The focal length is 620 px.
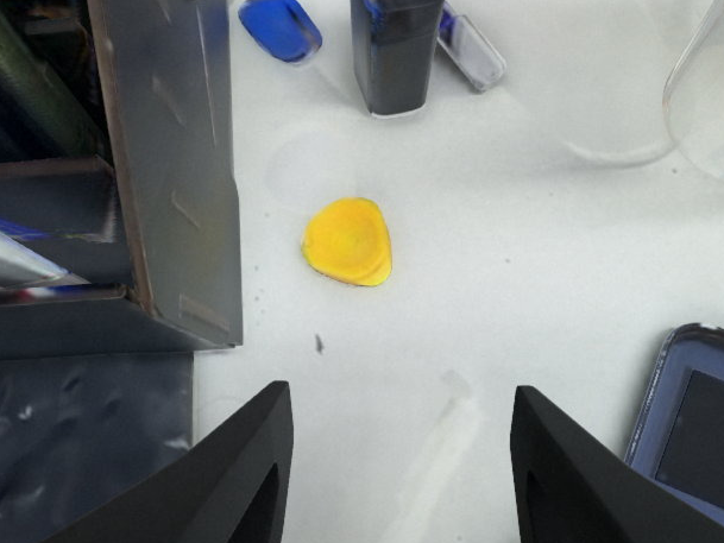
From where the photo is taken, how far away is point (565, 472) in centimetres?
8.0

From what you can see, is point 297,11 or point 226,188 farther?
point 297,11

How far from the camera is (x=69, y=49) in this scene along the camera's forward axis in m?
0.117

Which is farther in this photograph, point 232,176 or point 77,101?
point 232,176

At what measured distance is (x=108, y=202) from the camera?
0.133 metres

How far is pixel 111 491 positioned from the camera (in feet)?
0.608

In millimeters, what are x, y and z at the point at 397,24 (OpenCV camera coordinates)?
(9, -65, 164)

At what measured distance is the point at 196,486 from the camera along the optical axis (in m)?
0.071

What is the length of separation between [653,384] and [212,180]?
0.139m

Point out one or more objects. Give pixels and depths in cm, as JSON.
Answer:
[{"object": "black plug", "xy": [392, 42], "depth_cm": 17.1}, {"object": "small translucent block", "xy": [482, 55], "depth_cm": 20.3}, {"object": "yellow pry pick", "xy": [362, 246], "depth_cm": 20.1}, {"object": "blue pry pick", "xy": [270, 20], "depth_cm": 22.8}]

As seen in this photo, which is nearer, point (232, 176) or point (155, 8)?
point (155, 8)

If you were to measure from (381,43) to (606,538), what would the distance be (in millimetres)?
142

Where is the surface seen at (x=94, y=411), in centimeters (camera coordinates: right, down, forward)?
(-8.2, 4.3, 19.0)

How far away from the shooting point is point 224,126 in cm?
20.1

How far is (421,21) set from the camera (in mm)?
164

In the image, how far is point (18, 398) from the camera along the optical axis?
0.637ft

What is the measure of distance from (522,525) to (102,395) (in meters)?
0.138

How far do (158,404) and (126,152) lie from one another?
98 mm
